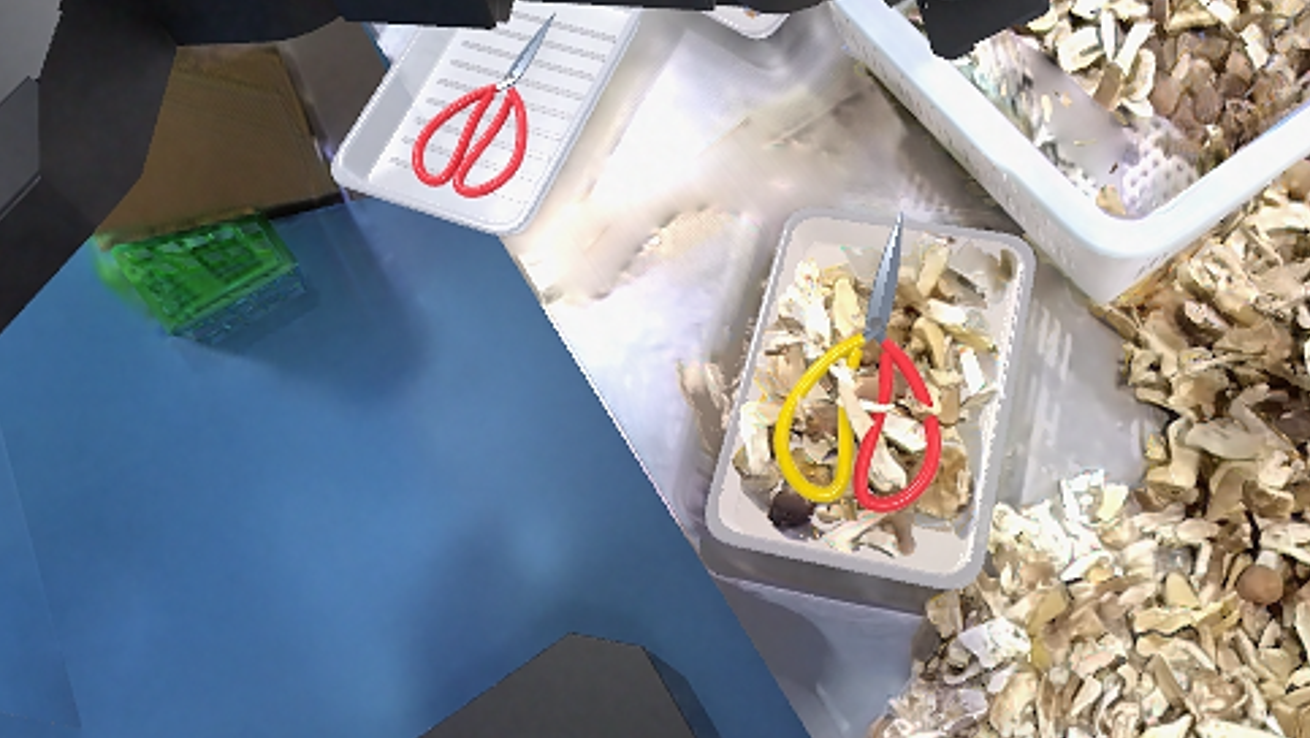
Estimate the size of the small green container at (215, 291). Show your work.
Actual size ~ 21.7 cm
Opposite edges: (146, 305), (276, 231)
Size in pixels = sqrt((276 - 146)**2 + (305 - 231)**2) = 150 px
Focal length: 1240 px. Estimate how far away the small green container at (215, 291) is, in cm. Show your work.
Distance = focal length * actual size / size in pixels = 1240 * 21.7 / 150 = 179.4 cm
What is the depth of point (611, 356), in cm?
93.1
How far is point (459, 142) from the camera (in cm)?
103.1
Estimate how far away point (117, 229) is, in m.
2.02
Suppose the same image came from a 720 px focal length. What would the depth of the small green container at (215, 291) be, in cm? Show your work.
Distance = focal length * actual size / size in pixels = 720 * 21.7 / 150 = 104.2 cm
